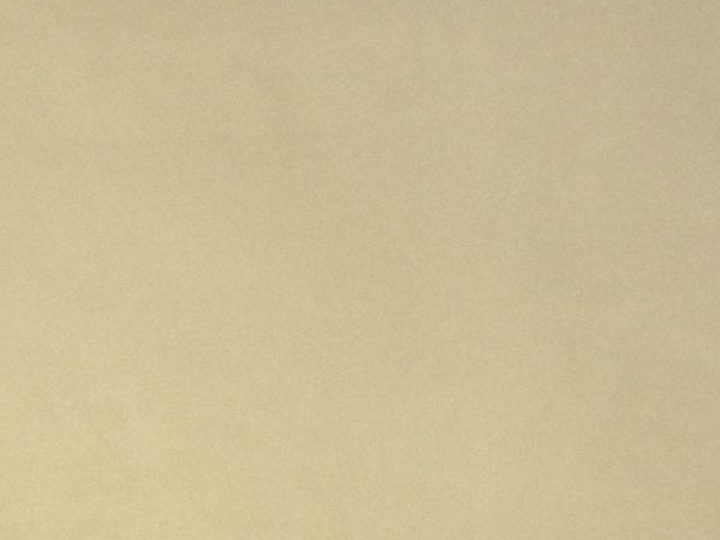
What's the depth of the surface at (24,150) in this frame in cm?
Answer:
22.3
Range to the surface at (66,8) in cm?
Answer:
21.9
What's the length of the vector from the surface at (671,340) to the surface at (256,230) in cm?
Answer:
11.3
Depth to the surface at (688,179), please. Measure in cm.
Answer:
26.8
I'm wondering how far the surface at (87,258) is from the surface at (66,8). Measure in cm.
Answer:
5.4
